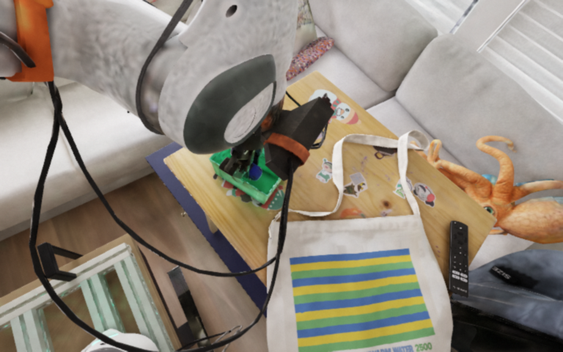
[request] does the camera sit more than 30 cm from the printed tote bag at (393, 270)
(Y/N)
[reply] Y.
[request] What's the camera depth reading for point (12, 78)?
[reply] Roughly 17.5 cm from the viewpoint.
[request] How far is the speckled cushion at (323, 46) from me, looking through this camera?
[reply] It's 155.1 cm away.
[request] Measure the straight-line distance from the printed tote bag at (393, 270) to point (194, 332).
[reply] ~97.7 cm
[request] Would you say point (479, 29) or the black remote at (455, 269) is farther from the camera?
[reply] Looks like point (479, 29).
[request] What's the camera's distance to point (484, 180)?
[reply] It's roughly 106.9 cm from the lens.
